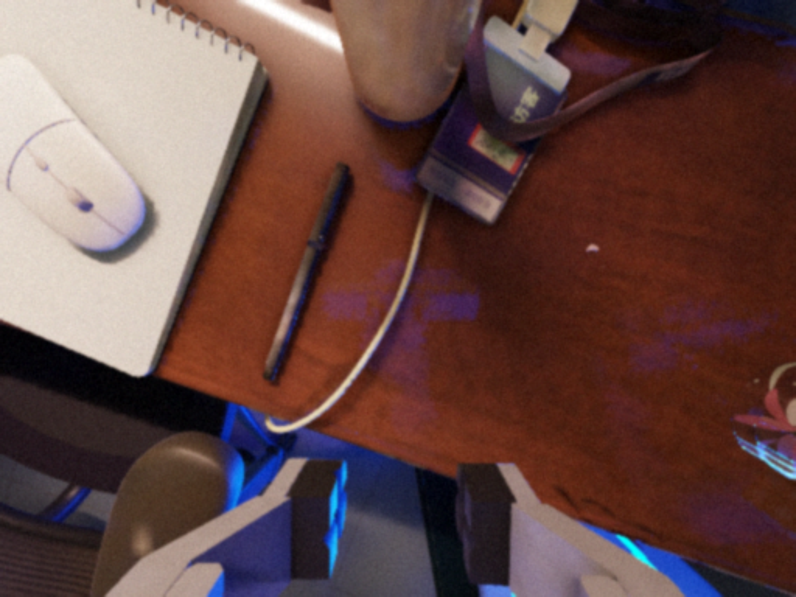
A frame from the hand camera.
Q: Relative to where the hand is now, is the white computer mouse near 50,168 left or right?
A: left
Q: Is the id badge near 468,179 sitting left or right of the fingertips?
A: right
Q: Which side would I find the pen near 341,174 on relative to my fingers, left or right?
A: left
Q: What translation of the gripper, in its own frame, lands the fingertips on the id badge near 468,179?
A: right: 2 inches; up: 5 inches; forward: 4 inches
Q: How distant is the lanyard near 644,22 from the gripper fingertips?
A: 10 inches
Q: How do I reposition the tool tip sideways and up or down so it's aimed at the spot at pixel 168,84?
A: left: 5 inches; up: 7 inches
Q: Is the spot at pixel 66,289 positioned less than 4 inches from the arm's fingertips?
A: no
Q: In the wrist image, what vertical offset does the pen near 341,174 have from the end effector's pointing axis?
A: up: 5 inches
